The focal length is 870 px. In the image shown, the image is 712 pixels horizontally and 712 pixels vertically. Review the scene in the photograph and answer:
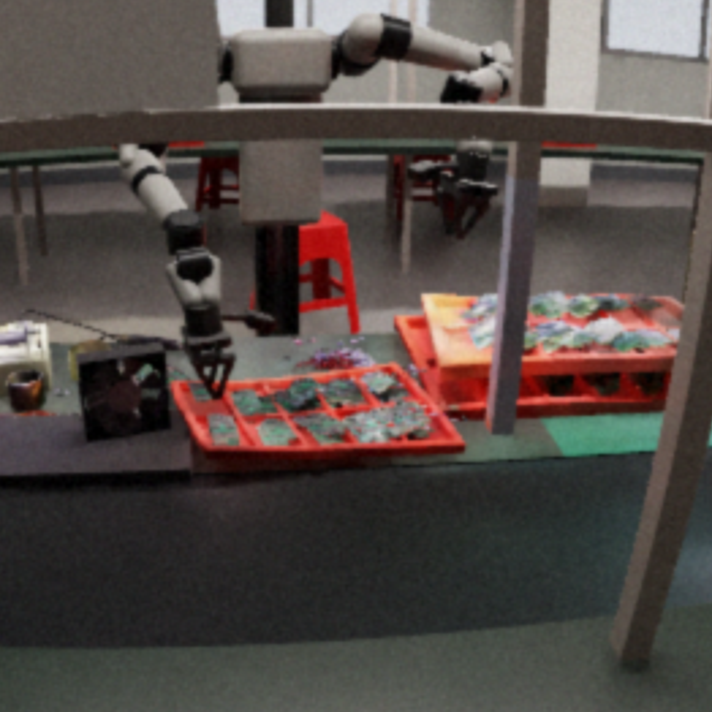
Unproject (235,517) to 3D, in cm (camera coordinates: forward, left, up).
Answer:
(111.5, 15.8, -21.2)

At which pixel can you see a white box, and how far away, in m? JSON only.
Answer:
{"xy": [33, 354], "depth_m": 1.402}

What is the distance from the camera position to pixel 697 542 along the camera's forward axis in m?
1.083

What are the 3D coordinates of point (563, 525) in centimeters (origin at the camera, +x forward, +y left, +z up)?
(111.8, -27.8, -22.4)

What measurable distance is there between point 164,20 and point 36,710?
0.651 m

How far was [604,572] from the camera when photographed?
3.367 ft

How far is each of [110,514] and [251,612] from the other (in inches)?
10.91

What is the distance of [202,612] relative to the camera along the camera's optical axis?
93.7 centimetres

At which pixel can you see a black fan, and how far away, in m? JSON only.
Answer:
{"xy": [104, 400], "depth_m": 1.221}

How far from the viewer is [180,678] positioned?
0.834 m

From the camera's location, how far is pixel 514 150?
116.6cm

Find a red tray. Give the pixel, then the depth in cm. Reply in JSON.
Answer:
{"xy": [436, 438], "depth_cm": 131.0}

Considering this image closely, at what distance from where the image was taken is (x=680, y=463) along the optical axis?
0.772 m

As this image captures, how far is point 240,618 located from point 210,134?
0.561 metres

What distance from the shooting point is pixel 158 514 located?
3.650 ft

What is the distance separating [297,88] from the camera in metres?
1.654
